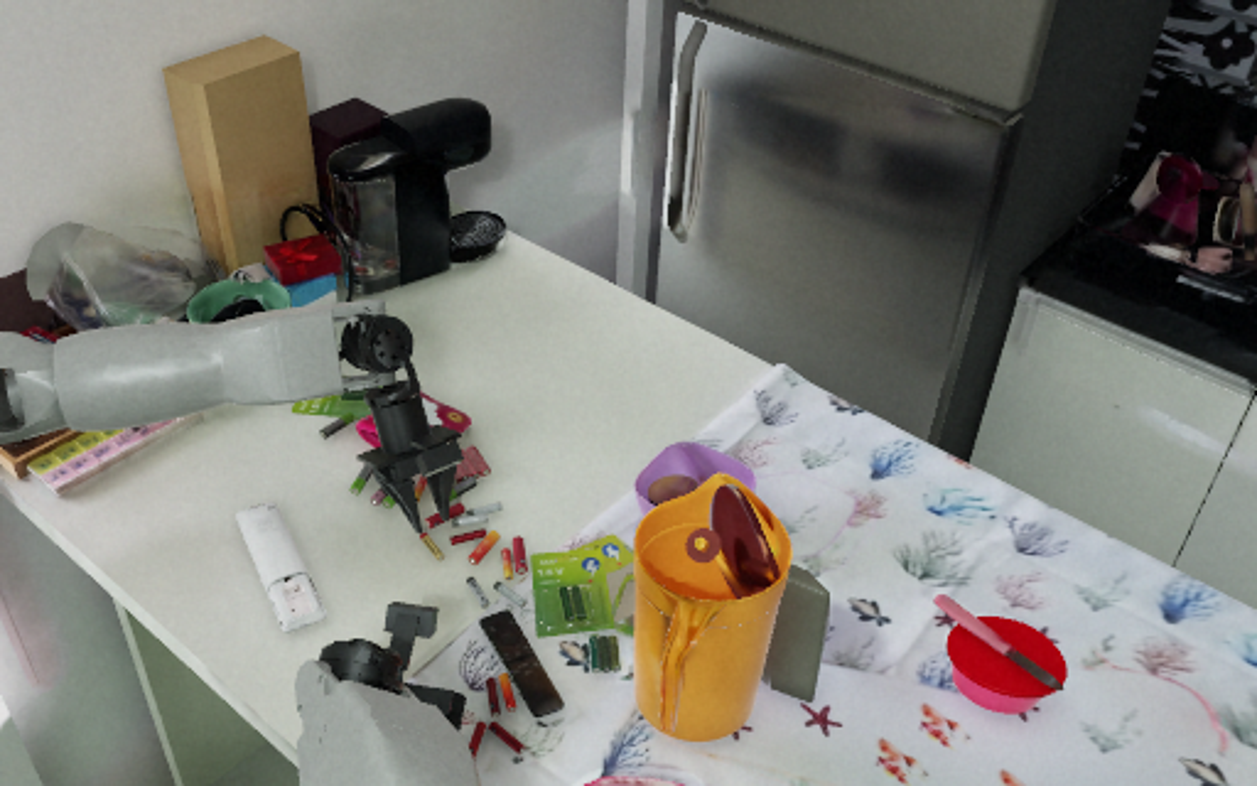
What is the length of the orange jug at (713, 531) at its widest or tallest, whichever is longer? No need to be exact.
0.3 m.
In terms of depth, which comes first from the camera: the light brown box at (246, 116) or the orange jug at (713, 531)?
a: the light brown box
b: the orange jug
b
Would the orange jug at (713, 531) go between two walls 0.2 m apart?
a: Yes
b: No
a
